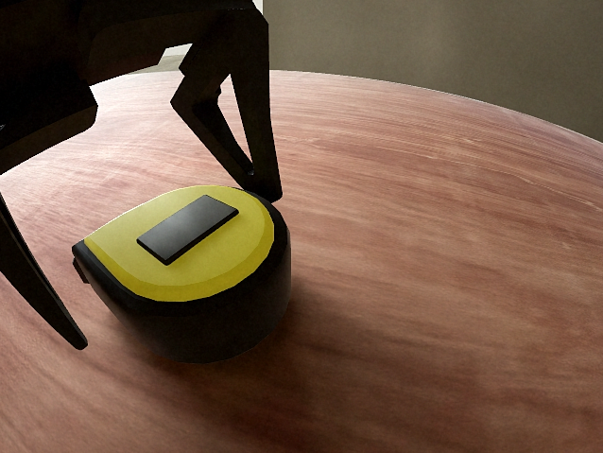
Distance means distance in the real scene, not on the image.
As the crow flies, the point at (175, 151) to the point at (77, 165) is 9.2 centimetres.
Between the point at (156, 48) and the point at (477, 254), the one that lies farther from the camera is the point at (477, 254).
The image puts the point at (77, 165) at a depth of 21.5 centimetres.
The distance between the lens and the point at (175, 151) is 22.7 centimetres.
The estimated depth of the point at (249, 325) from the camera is 8.8 centimetres.
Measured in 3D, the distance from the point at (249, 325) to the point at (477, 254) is 11.9 centimetres.
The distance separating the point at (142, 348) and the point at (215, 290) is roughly 4.9 centimetres.
